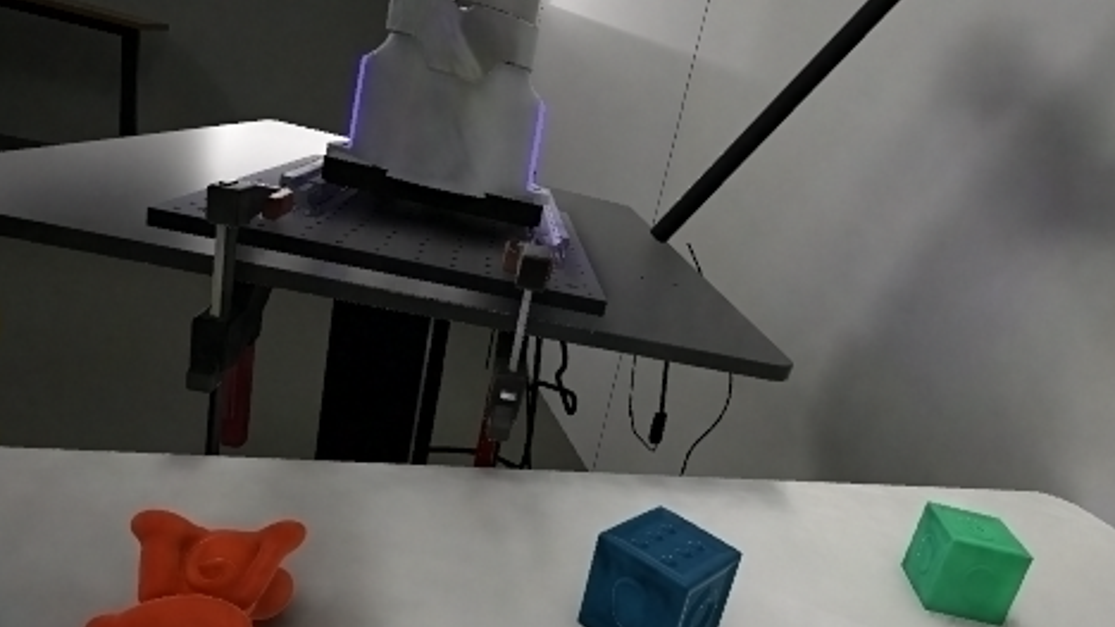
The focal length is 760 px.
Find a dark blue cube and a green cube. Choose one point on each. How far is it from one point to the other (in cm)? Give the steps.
Dark blue cube: pixel (637, 604), depth ~ 36.9 cm
Green cube: pixel (968, 585), depth ~ 49.0 cm
Offset in the image plane ~ 20.9 cm
Depth offset = 49.0 - 36.9 = 12.1 cm
Distance = sqrt(offset in the image plane**2 + depth offset**2) = sqrt(20.9**2 + 12.1**2) = 24.1 cm
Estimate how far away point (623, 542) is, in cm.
37.3
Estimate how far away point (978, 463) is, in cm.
89.1
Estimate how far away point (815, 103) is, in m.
1.245
